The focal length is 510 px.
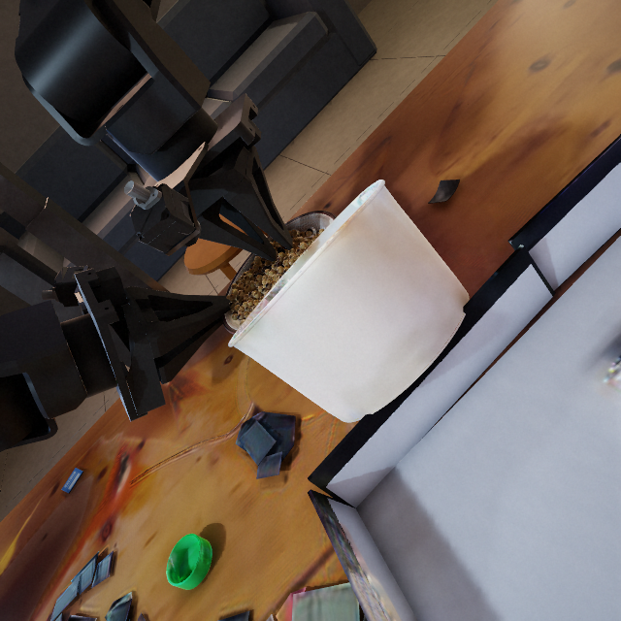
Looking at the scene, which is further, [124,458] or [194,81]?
[124,458]

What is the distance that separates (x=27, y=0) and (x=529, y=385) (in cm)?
37.1

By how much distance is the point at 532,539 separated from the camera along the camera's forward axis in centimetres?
20.4

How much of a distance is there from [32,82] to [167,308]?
0.571 ft

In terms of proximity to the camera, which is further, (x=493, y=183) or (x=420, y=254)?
(x=493, y=183)

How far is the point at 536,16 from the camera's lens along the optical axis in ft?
1.50

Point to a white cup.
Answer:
[364,319]

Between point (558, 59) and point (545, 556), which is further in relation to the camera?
point (558, 59)

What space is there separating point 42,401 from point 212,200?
0.17 metres

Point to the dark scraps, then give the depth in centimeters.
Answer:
[258,435], 34.2 centimeters

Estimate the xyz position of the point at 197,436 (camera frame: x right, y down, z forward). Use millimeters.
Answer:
(-89, 99, 399)

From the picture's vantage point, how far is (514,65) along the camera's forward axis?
1.408 feet

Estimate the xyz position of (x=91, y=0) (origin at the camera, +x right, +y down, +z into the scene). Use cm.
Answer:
(-11.9, -16.9, 27.7)

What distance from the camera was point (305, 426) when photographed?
1.078ft

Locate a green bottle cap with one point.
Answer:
(188, 569)

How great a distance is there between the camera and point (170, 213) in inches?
10.28

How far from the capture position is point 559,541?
19.7 cm

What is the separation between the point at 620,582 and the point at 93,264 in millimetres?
808

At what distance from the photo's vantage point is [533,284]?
0.850 ft

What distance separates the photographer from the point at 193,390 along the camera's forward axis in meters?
0.44
